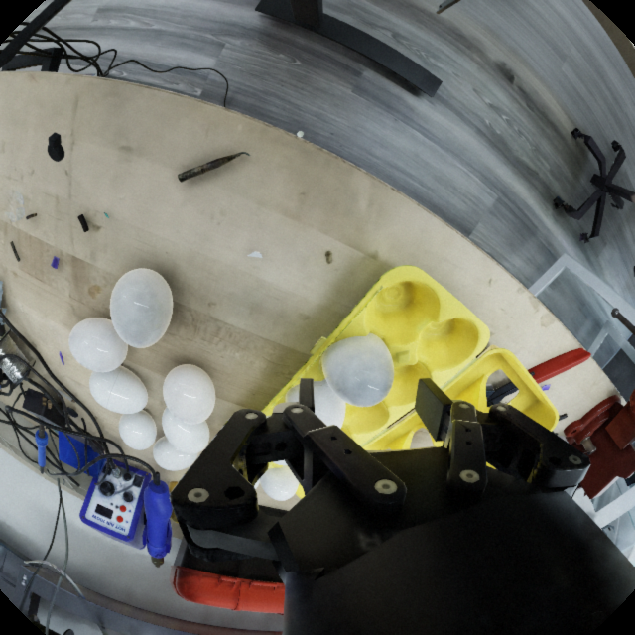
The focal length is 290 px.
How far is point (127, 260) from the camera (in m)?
0.175
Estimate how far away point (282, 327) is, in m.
0.209
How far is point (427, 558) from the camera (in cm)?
2.9
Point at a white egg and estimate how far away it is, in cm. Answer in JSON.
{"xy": [363, 358], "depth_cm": 16.0}
